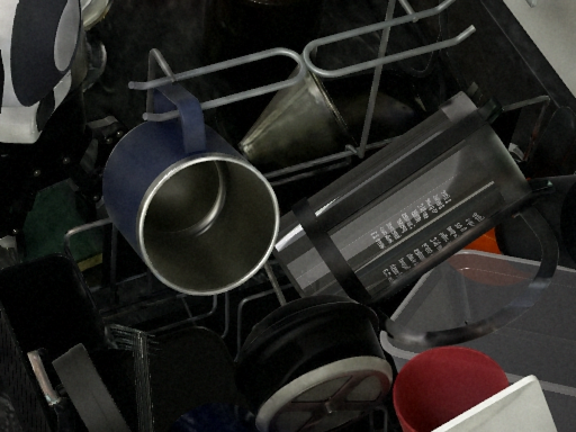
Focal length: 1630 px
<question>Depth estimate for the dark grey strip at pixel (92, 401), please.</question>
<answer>Approx. 1012 mm.</answer>
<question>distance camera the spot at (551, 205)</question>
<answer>Approx. 1178 mm.</answer>
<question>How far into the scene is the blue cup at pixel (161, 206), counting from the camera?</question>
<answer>Approx. 1053 mm.</answer>
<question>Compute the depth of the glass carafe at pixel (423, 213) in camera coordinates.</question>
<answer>Approx. 1145 mm.</answer>
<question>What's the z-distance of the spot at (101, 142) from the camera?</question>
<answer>Approx. 1265 mm.</answer>
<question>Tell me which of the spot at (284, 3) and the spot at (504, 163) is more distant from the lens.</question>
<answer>The spot at (284, 3).</answer>
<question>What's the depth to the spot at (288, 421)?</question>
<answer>Approx. 1071 mm.</answer>
